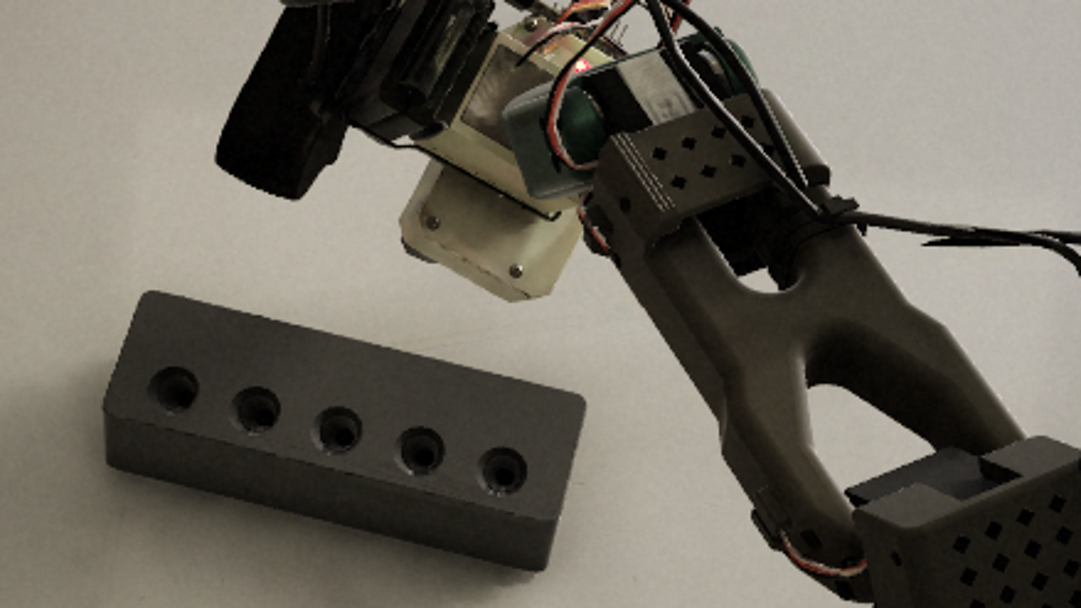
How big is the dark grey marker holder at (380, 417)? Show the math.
Real size: about 14.5 cm
Opposite edges: (113, 374), (568, 485)
Apparent size = sqrt((568 - 113)^2 + (485 - 374)^2) = 468 px
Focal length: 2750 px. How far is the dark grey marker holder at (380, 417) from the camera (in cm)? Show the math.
Distance from the camera = focal length * real size / apparent size = 2750 * 14.5 / 468 = 85.2 cm
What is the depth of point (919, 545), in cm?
58.2
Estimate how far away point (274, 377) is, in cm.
85.5
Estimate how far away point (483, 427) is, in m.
0.853
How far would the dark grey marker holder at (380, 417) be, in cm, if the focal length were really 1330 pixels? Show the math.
Distance from the camera = focal length * real size / apparent size = 1330 * 14.5 / 468 = 41.2 cm
